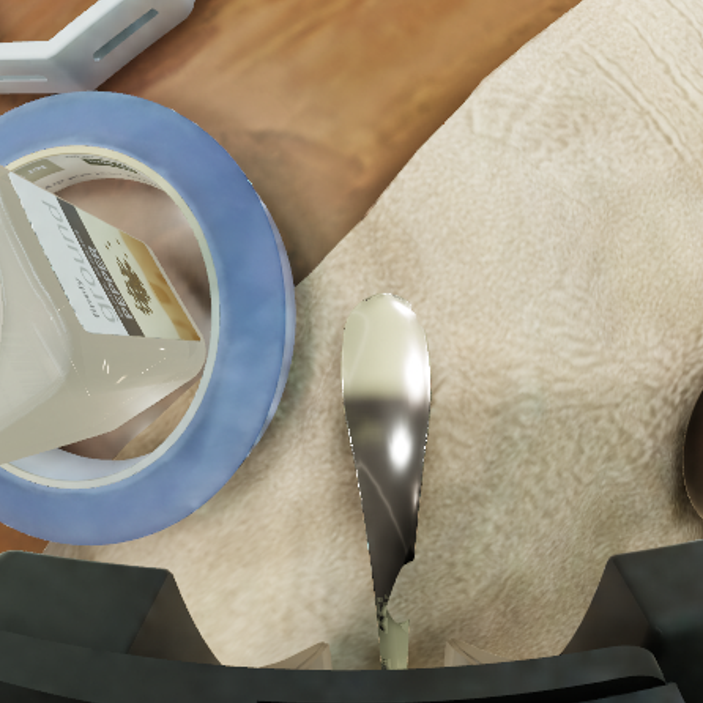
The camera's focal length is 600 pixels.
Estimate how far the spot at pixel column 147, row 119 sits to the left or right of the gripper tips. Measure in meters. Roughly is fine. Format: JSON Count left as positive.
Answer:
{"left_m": 0.06}
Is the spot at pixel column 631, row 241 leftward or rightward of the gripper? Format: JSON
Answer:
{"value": "right"}
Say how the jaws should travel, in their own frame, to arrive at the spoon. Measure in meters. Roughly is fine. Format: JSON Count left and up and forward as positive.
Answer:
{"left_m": 0.00, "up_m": 0.04, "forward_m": 0.02}
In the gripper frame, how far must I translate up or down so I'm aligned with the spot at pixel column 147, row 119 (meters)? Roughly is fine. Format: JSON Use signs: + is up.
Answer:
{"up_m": 0.13}
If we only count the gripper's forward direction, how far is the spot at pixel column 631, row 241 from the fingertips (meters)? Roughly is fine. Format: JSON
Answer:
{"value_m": 0.05}
